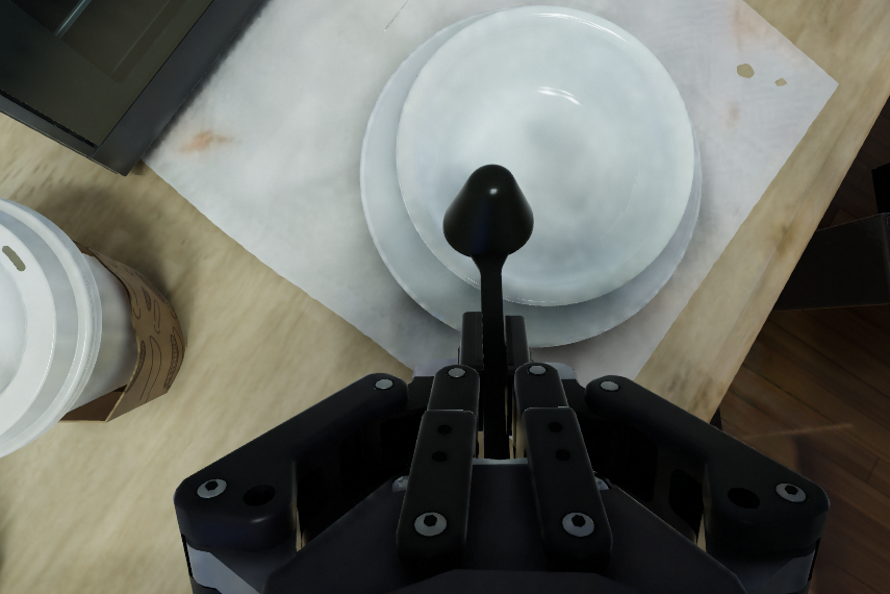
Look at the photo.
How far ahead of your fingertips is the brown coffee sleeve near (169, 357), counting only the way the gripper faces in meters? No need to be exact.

0.07m

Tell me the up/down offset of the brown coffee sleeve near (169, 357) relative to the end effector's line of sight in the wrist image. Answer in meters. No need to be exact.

down 0.05m

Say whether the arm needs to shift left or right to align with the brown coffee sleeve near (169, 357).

left

